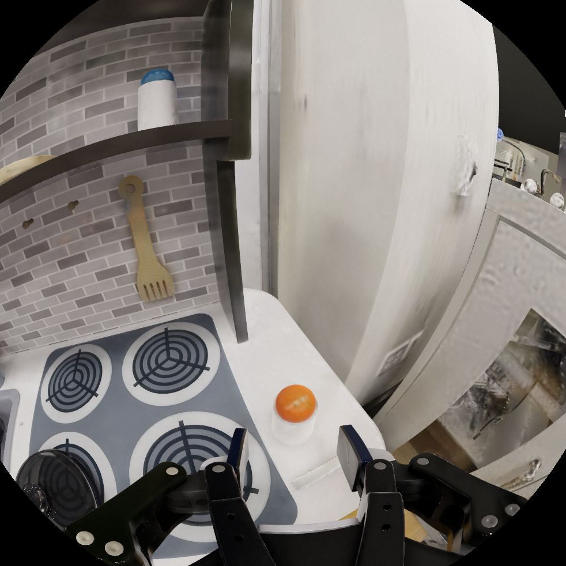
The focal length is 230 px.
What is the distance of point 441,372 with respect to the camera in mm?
393

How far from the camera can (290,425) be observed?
128 millimetres

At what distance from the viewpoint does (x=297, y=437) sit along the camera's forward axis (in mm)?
140

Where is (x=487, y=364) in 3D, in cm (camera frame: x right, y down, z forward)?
(37.9, 15.3, 28.6)

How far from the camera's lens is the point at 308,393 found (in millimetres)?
135

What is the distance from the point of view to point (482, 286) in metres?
0.29

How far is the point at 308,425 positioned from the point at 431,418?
0.52 meters

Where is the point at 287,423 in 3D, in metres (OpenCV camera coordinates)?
(0.003, 0.090, 0.129)

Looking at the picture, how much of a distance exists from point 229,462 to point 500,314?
1.411 ft

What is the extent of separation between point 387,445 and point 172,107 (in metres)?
0.94

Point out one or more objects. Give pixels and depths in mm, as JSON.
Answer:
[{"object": "white orange-topped container", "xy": [289, 426], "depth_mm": 129}, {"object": "wooden utensil", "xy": [157, 280], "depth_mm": 239}, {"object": "flat off-white strip", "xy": [309, 477], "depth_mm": 125}]

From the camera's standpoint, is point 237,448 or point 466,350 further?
point 466,350

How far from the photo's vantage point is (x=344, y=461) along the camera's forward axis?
0.304 ft

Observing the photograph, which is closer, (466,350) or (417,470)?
(417,470)

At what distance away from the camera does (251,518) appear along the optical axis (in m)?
0.04

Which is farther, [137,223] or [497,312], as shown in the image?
[497,312]

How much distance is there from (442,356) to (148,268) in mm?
543

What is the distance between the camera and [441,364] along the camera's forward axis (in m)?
0.39
